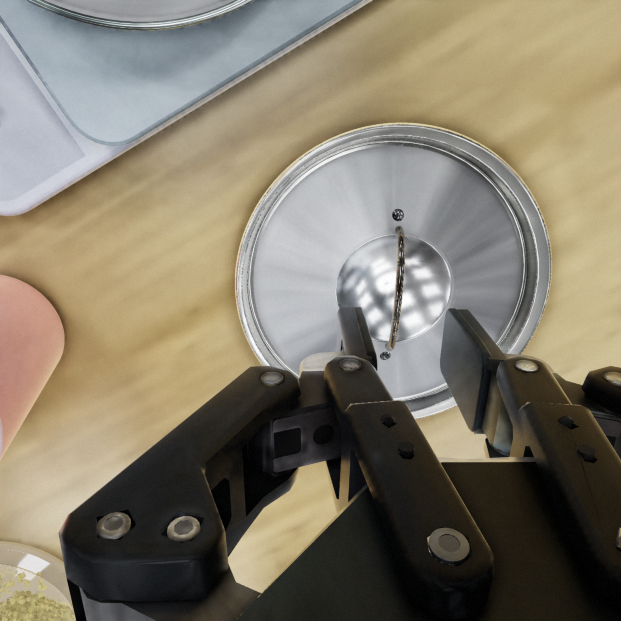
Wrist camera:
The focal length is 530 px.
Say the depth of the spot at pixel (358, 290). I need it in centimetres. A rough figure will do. The spot at pixel (358, 290) appears at a camera distance of 21 centimetres.
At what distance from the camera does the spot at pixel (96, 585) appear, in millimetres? From where the picture was taken, the spot at pixel (96, 585) is about 74 millimetres away.
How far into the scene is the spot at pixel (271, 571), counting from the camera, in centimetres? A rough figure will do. The z-distance from the camera to the spot at pixel (271, 571) is 27 centimetres.
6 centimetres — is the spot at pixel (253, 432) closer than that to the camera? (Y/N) N.
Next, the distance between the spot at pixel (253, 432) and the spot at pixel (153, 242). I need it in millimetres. The distance from the spot at pixel (253, 432) to the spot at pixel (153, 242) is 121 millimetres.
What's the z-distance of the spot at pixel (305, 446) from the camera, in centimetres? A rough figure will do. The spot at pixel (305, 446) lies at roughly 12 centimetres from the camera.
